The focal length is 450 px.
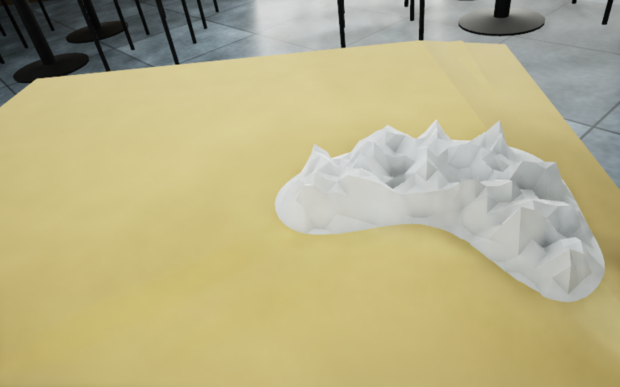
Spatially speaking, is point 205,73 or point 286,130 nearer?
point 286,130

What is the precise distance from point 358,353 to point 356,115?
0.242 metres

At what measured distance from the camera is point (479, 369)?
8.12 inches

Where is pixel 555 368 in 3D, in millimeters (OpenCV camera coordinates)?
(110, 78, 202)

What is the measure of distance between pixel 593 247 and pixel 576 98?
1.562m

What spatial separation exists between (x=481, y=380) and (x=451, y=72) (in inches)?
13.37

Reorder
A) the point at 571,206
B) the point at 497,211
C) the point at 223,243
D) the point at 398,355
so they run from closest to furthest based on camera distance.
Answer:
the point at 398,355
the point at 571,206
the point at 497,211
the point at 223,243

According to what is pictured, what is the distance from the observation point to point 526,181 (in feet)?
0.907

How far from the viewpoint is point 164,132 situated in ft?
1.410

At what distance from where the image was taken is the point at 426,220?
0.943 feet

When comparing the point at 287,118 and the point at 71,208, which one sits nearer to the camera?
the point at 71,208

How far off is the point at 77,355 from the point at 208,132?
0.758ft

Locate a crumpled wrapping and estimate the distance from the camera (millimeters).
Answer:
[495,209], 269 millimeters

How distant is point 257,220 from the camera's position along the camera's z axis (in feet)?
1.016

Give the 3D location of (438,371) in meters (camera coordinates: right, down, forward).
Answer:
(0.059, 0.082, 0.208)

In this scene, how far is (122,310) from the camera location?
0.260 metres

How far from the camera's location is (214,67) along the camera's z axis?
21.68 inches

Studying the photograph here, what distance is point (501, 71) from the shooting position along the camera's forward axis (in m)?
0.468
